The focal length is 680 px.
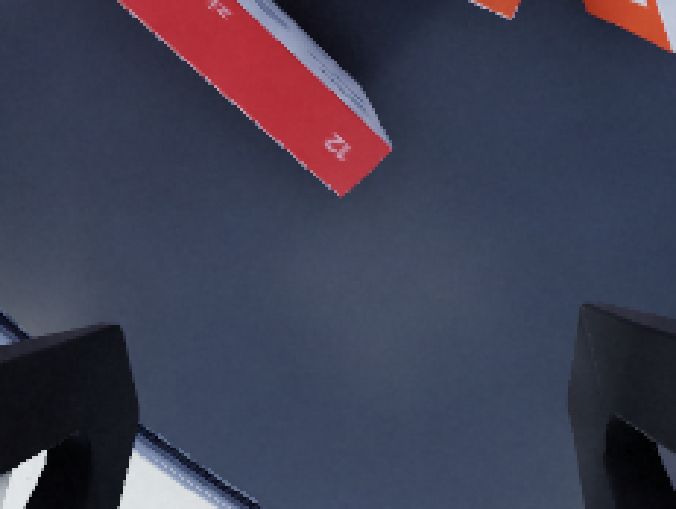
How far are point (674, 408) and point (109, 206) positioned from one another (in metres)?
0.13

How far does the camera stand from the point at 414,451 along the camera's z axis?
0.686 feet

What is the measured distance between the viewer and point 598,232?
175 mm

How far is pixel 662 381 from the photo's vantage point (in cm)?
5.1

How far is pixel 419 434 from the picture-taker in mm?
205

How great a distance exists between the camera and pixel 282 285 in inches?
6.72

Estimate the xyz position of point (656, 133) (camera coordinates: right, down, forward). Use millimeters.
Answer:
(83, -31, 162)

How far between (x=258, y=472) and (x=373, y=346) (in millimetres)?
59

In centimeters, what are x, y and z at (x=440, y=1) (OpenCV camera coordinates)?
(2.2, -5.4, 13.9)

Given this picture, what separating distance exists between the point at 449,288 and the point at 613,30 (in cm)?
7.8

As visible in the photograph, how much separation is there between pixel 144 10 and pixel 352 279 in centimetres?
9.3

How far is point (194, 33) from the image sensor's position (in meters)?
0.10

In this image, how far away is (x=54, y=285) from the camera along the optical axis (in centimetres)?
16.3

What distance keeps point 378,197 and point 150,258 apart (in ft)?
0.19

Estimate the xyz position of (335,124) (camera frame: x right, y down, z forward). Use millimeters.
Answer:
(-1, -22, 112)

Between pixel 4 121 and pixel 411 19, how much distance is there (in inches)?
3.68

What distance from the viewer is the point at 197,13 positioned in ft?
0.33

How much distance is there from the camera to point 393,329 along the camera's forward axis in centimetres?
18.2
